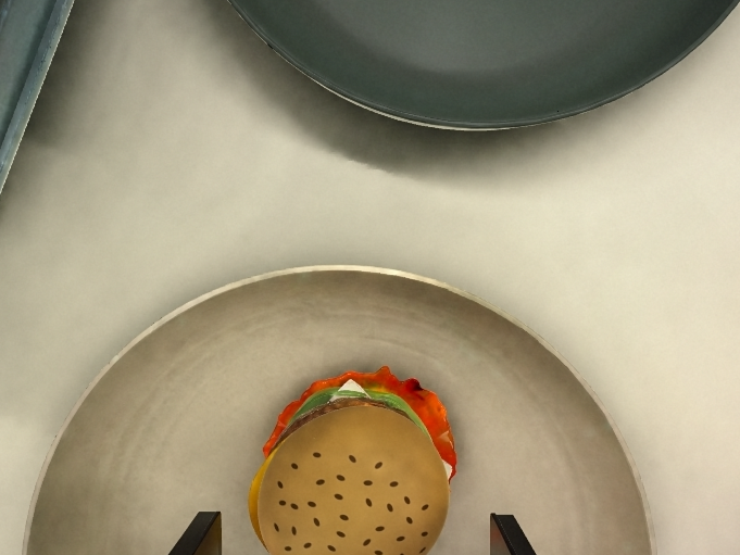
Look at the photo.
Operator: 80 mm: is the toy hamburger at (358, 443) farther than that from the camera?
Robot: yes
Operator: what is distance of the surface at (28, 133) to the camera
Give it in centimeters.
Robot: 22.6 cm
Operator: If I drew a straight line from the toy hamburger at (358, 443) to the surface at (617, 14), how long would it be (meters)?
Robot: 0.218 m
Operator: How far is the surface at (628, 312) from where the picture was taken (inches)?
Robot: 8.9 in
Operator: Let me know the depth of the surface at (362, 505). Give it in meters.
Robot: 0.157 m
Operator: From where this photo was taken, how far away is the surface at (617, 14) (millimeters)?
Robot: 221 mm
